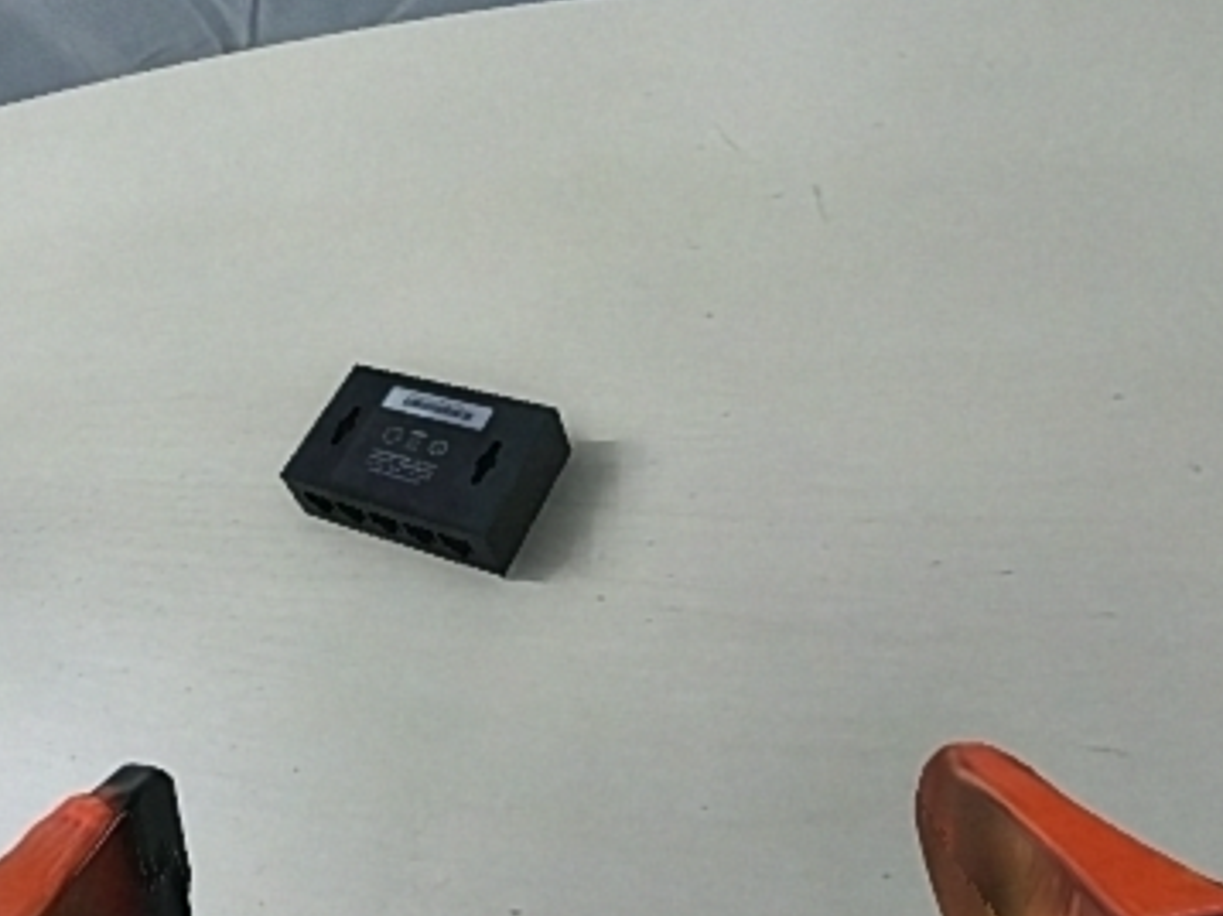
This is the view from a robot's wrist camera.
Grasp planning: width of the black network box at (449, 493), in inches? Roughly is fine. approx. 2 in
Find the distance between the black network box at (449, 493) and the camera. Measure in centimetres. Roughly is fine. approx. 33 cm
